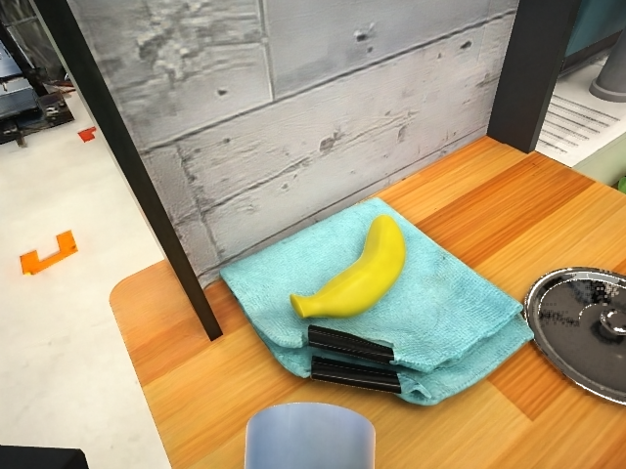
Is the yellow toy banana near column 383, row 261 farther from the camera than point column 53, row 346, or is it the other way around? point column 53, row 346
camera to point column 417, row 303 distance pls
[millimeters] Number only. 264
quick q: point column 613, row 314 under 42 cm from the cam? yes
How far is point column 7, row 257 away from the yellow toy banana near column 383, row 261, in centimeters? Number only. 131.8
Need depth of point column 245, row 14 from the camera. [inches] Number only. 8.3
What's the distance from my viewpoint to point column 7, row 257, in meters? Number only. 1.166
